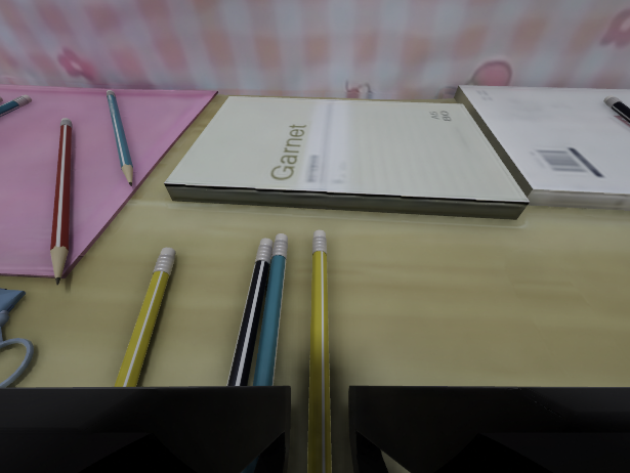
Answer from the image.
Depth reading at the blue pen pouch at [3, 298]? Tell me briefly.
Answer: Depth: 4.7 in.
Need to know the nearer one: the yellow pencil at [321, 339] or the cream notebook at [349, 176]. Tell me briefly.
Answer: The yellow pencil is closer.
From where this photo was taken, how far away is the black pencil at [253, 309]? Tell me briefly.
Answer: Roughly 4.4 in.
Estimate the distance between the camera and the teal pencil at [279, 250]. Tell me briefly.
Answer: Approximately 5.3 in.
